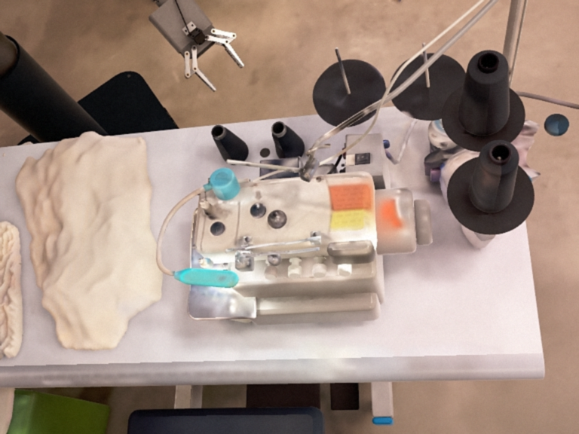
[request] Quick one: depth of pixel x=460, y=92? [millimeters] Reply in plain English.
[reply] Pixel x=460, y=92 sits about 1029 mm away.
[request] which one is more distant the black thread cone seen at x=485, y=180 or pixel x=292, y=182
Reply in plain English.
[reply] Pixel x=292, y=182 lies farther out.
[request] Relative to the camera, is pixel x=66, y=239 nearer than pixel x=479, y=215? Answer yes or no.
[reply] No
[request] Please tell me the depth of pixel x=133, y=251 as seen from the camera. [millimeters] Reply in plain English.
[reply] It's roughly 1272 mm from the lens.
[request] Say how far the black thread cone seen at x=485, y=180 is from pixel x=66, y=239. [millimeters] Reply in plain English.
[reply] About 849 mm apart.
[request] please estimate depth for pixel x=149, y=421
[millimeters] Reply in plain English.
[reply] Somewhere near 1456 mm.
